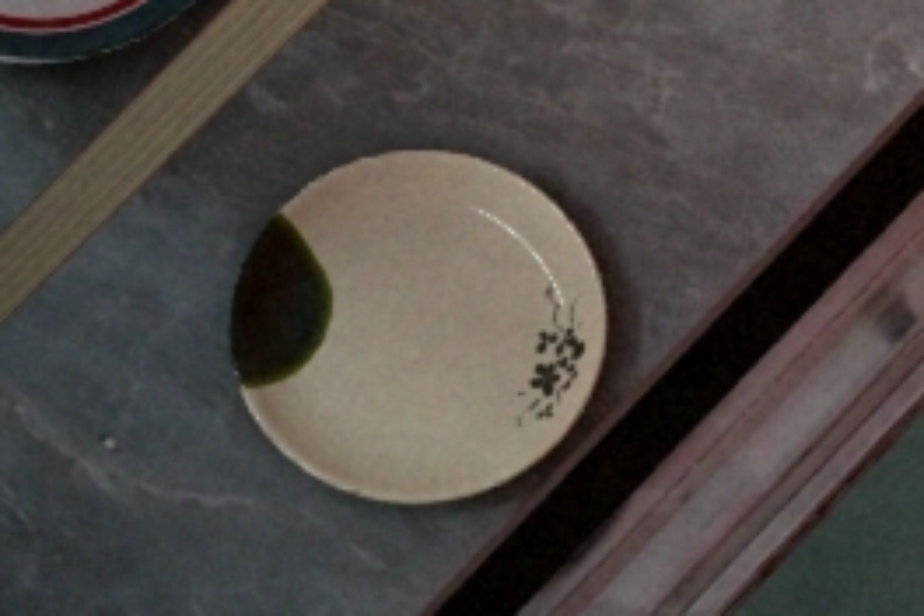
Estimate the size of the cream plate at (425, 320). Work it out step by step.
True size: about 15.1 cm
Edge pixels: (227, 327), (604, 327)
Size in the image = 604 - 227 = 377 px
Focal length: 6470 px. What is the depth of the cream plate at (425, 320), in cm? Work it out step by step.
Depth = focal length * true size / size in the image = 6470 * 15.1 / 377 = 259.1 cm
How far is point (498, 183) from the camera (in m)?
2.633
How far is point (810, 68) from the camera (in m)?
2.679
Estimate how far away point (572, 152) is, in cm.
265.9
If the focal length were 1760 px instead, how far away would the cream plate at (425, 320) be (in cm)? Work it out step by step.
Depth = focal length * true size / size in the image = 1760 * 15.1 / 377 = 70.5 cm
